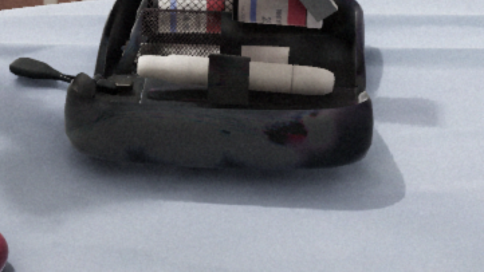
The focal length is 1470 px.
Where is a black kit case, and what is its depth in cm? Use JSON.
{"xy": [220, 113], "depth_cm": 69.8}
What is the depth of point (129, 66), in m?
0.819
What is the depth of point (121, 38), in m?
0.857
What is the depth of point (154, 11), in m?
0.843
